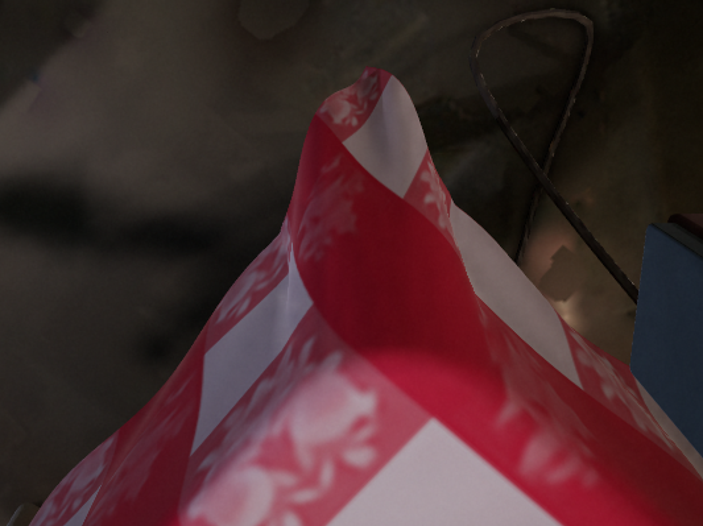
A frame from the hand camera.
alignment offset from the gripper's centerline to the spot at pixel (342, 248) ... Right 10 mm, down 68 mm
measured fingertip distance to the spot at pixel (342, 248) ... 245 mm
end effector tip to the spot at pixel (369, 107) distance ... 392 mm
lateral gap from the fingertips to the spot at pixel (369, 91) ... Right 31 mm
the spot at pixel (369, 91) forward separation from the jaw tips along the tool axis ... 414 mm
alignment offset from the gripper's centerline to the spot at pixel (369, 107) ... Right 30 mm, down 25 mm
